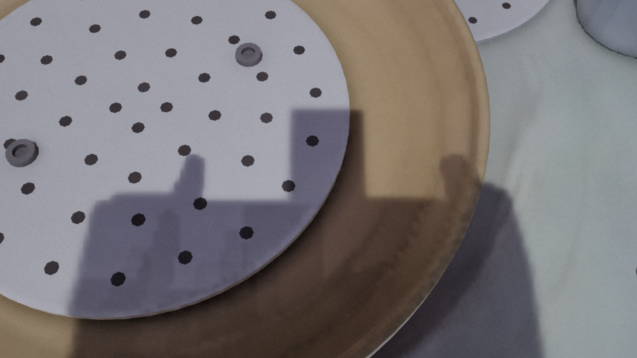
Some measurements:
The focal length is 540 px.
Input: please estimate depth for the spot at <119, 38>
Output: 24 cm
Input: distance from the spot at <636, 206> to the spot at <109, 117>?
Output: 24 cm
Input: Let me know the depth of the spot at <510, 76>.
Output: 30 cm
Input: Say the depth of the spot at <480, 103>.
Output: 21 cm
Input: Could you tell me how far apart the spot at <611, 29> and the spot at <119, 38> really are?
Output: 25 cm
Input: Does the spot at <109, 117> sit beyond the 10 cm mark from the camera?
Output: yes
Input: Of the spot at <636, 206> and the spot at <119, 290>, which one is farther from the camera?
Output: the spot at <636, 206>
